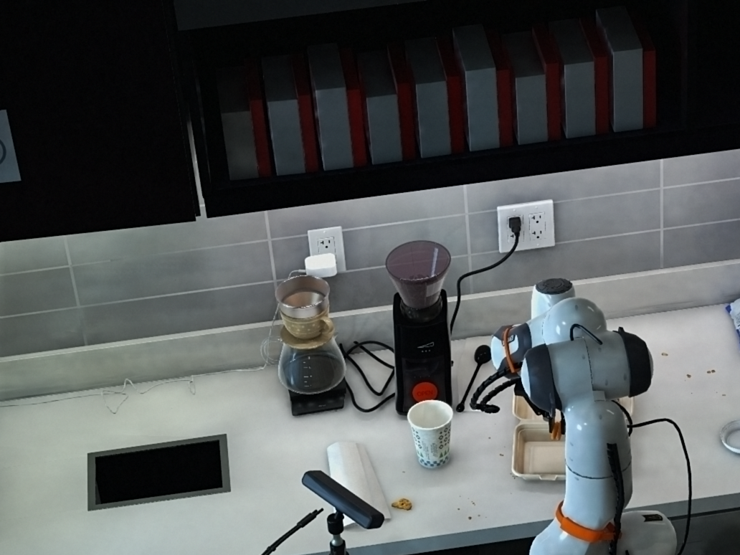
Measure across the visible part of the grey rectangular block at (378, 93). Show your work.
Physical size: about 21.2 cm
Opposite edges: (374, 50), (385, 162)
Size in the image = sqrt((385 - 374)^2 + (162 - 50)^2) = 113 px
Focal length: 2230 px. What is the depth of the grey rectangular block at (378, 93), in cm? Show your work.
Distance from the camera = focal length * physical size / size in the image = 2230 * 21.2 / 113 = 418.4 cm
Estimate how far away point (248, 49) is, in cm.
423.5
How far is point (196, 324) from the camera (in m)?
4.62
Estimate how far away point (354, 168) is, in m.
4.08
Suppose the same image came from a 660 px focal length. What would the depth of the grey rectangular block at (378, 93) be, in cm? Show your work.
Distance from the camera = focal length * physical size / size in the image = 660 * 21.2 / 113 = 123.8 cm
